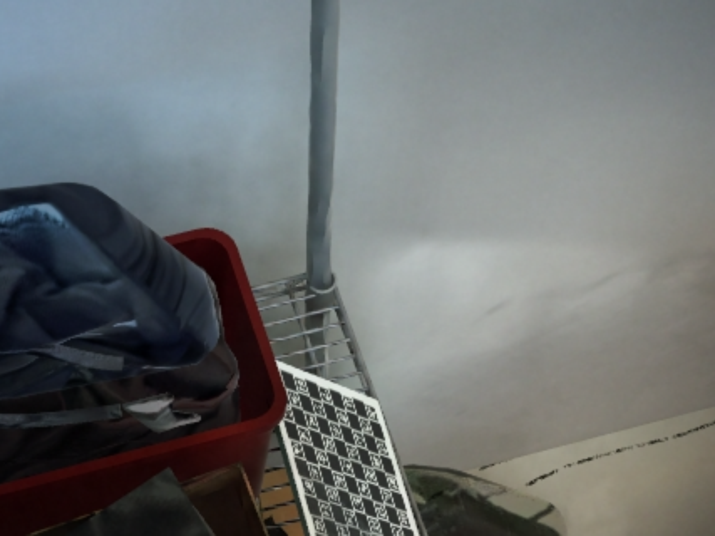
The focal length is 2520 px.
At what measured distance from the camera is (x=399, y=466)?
251.0 cm

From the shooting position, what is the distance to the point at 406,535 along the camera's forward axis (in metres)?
2.45

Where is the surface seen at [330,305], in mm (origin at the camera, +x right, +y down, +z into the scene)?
(-28, 39, 2633)

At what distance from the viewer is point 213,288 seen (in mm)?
2369

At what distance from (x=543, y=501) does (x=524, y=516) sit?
4.0 cm

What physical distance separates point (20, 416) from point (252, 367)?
27.7cm

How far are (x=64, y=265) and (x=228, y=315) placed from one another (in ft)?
1.22

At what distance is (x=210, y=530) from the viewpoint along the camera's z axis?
88.77 inches

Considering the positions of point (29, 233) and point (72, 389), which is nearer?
point (29, 233)

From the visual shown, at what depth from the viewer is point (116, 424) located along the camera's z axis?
2.31 meters

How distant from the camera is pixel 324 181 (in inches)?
95.62

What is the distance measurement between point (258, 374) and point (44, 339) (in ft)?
0.96

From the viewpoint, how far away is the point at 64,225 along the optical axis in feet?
6.91

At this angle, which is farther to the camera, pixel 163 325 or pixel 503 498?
pixel 503 498

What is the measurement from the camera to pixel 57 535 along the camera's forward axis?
7.417 ft

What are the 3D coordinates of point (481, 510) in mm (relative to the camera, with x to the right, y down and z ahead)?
(157, 306, 3186)

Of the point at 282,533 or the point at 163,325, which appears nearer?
the point at 163,325

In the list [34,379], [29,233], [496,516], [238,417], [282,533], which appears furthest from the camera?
[496,516]

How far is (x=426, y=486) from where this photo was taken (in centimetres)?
320.1

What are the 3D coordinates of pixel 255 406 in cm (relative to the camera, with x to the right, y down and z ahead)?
(-9.8, 13.3, 242.9)

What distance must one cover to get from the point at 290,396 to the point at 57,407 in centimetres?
24.1

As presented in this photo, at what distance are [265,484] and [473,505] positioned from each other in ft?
1.31

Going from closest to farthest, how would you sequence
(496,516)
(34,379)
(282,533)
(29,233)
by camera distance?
(29,233), (34,379), (282,533), (496,516)
